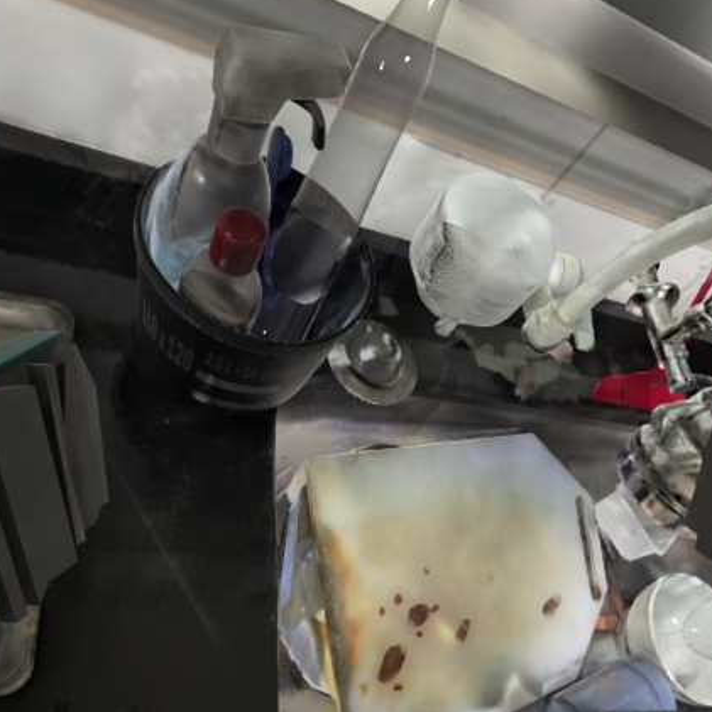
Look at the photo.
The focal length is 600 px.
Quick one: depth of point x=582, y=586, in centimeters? 64 cm.
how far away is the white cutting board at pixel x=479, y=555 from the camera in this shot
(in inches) 23 in.
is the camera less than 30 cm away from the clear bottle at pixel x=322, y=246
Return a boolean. False
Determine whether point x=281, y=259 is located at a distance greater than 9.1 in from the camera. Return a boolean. True
